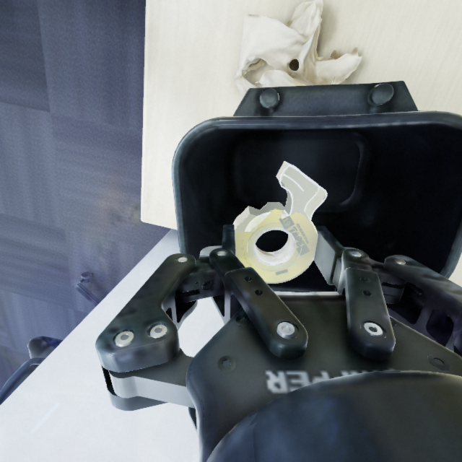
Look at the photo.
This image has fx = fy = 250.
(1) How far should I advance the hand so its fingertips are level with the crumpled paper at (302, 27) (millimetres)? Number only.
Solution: 124
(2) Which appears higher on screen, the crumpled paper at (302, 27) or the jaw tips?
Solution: the crumpled paper at (302, 27)
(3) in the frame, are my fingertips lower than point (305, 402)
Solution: no
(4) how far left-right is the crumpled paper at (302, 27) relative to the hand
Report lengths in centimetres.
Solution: 3.7 to the right
